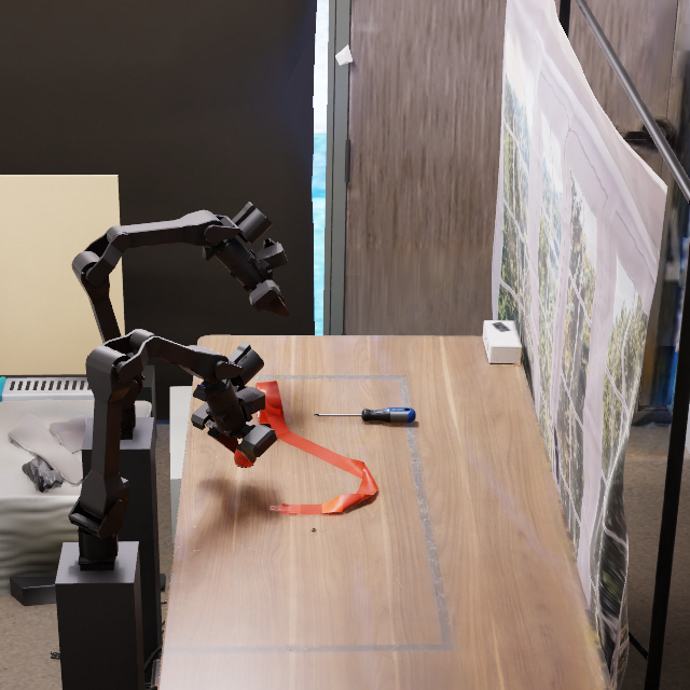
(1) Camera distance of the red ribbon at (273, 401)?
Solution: 3.69 m
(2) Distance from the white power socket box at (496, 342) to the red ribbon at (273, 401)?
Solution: 0.60 m
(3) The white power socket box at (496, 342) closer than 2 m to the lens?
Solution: No
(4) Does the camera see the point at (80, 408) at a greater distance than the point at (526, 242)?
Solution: Yes
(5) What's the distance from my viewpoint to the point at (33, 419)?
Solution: 4.93 m
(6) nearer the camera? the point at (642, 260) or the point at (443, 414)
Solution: The point at (642, 260)
